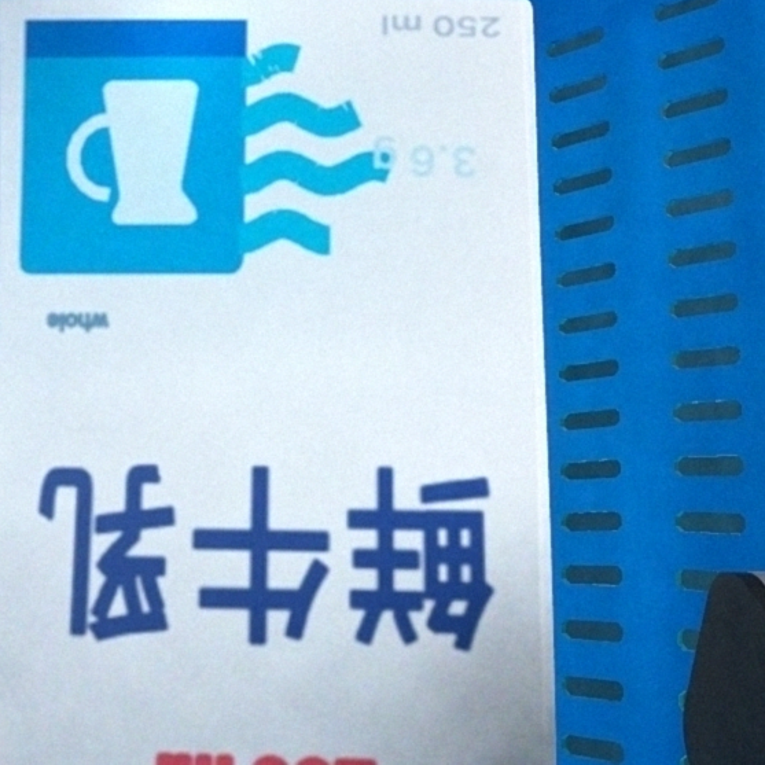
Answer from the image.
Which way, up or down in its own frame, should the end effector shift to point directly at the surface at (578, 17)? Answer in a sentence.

Move the gripper up.

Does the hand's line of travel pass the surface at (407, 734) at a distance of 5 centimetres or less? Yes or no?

Yes.

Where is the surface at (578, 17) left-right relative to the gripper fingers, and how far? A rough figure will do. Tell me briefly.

5 centimetres to the right.

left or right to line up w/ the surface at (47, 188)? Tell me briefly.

From what I can see, left.

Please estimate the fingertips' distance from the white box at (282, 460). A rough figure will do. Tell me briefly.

Around 2 centimetres, I'd say.

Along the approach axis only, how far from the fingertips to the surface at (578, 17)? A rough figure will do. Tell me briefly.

Looks like 8 centimetres.

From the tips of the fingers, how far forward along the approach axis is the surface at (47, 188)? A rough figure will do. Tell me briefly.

Still 4 centimetres.

